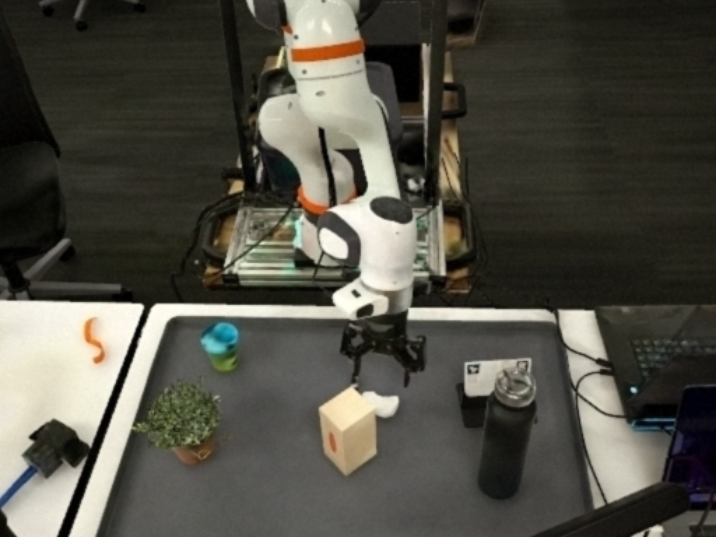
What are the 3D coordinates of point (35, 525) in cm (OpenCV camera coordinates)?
(-54.6, 43.5, 121.2)

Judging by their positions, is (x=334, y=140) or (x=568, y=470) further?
(x=334, y=140)

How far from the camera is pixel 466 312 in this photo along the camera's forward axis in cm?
153.1

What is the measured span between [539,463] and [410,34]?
135.1 centimetres

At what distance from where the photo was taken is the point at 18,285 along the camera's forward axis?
2.500 metres

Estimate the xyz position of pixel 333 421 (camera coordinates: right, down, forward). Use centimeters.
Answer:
(-4.0, 24.8, 117.6)

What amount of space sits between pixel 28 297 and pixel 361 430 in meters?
1.744

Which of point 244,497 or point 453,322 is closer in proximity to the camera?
point 244,497

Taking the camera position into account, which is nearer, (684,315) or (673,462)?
(673,462)

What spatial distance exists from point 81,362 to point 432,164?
0.909m

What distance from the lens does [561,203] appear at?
300.9 centimetres

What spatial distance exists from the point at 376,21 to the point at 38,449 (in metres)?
1.545

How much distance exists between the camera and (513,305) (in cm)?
259.3

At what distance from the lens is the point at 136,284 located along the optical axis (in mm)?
2743

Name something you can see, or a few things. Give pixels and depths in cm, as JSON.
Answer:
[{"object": "potted plant", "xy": [190, 435], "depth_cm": 118.6}, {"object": "wooden box", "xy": [340, 424], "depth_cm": 117.1}, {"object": "black flask", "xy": [506, 462], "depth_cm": 112.8}]

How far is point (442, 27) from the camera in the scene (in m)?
1.520

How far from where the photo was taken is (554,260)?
9.045 ft

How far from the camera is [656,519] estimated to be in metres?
0.719
